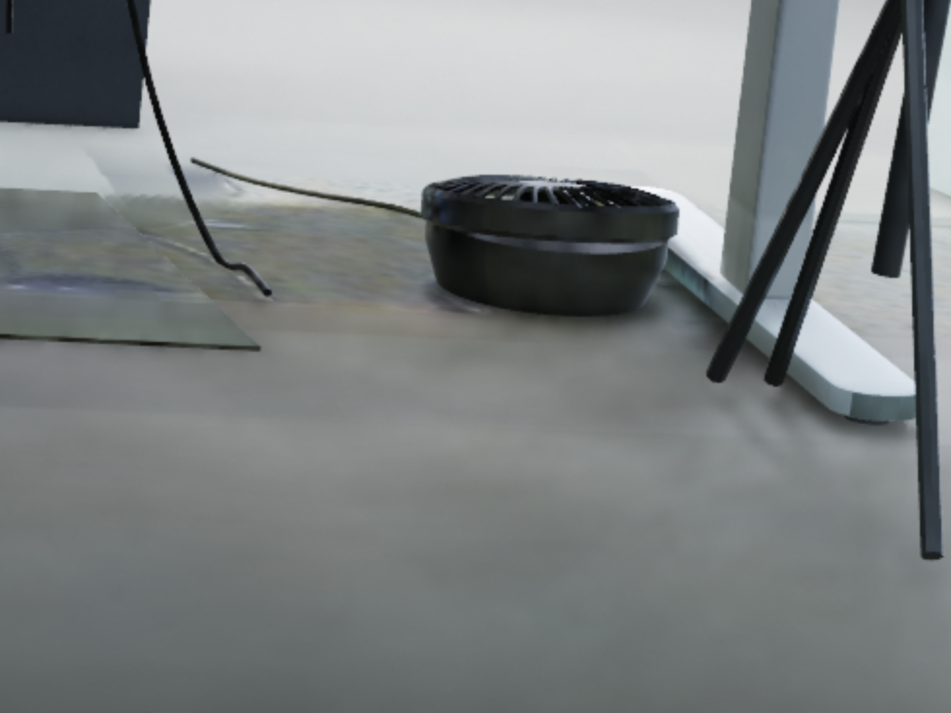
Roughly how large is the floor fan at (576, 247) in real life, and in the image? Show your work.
Actual size ~ 19.4 cm
Edges: (425, 236), (667, 255)
Size in the image = sqrt((667 - 425)**2 + (255 - 236)**2) = 243 px
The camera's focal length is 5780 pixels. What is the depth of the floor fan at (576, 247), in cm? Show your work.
Depth = focal length * actual size / size in the image = 5780 * 19.4 / 243 = 461.4 cm
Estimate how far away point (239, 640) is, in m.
3.648
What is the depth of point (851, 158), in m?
4.250
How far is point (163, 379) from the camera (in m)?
4.268
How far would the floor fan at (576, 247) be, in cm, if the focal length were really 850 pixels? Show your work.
Depth = focal length * actual size / size in the image = 850 * 19.4 / 243 = 67.9 cm
